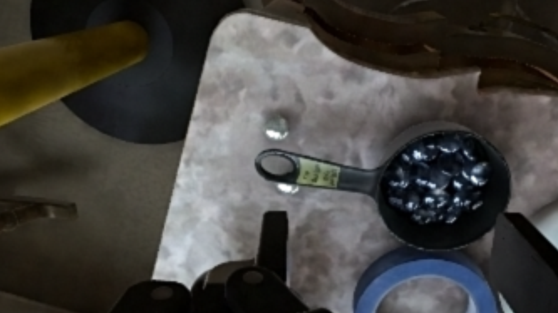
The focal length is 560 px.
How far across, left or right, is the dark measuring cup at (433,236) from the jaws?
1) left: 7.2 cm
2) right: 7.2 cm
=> 2) right: 7.2 cm
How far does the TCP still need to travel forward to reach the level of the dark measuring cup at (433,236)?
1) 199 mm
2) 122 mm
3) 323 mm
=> 1) 199 mm
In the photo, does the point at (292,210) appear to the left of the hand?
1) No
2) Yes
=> 2) Yes
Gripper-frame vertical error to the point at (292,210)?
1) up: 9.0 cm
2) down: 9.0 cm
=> 2) down: 9.0 cm
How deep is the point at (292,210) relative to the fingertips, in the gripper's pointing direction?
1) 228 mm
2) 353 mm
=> 1) 228 mm
